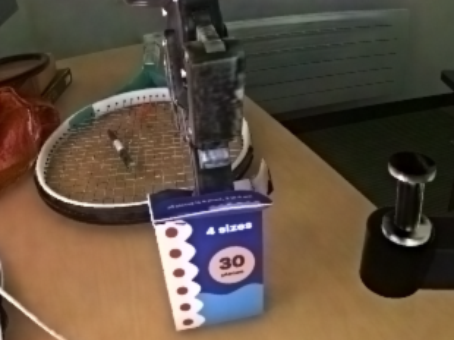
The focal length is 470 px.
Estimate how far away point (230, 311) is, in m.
0.344
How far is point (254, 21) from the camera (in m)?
1.912
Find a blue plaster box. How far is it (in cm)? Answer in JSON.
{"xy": [195, 254], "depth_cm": 30.7}
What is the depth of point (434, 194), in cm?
179.7
